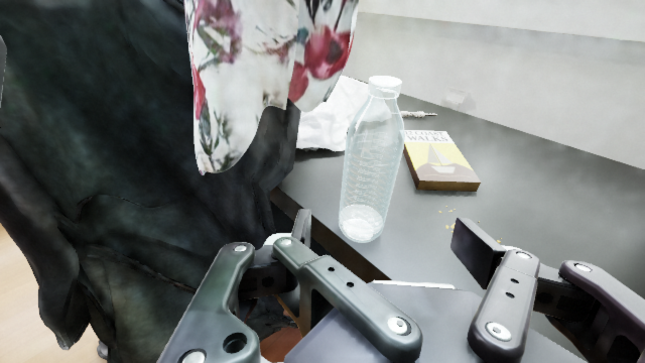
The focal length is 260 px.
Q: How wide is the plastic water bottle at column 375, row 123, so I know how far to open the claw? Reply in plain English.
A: A gripper closing on the plastic water bottle at column 375, row 123 needs an opening of about 2.2 inches.
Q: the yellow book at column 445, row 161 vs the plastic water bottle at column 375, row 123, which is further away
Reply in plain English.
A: Of the yellow book at column 445, row 161 and the plastic water bottle at column 375, row 123, the one sitting further away is the yellow book.
